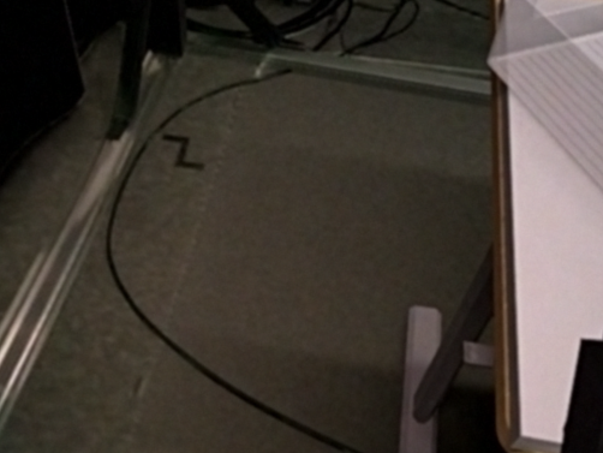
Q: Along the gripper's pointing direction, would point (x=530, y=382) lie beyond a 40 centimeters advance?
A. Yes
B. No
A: B
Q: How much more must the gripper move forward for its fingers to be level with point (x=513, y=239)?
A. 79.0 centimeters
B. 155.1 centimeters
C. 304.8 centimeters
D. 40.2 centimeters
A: D
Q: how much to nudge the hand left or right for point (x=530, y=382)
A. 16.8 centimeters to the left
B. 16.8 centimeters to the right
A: B
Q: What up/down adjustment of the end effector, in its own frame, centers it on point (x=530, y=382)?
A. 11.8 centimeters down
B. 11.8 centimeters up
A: A
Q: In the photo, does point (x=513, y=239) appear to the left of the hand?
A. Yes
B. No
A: B
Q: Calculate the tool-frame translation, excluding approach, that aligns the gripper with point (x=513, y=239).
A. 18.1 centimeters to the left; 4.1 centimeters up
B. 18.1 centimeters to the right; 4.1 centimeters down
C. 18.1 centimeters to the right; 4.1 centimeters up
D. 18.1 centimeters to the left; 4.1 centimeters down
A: B
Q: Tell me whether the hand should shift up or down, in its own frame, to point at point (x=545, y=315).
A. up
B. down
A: B
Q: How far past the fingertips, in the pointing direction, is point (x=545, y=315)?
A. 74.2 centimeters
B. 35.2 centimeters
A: B
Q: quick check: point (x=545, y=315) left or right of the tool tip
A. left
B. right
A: B
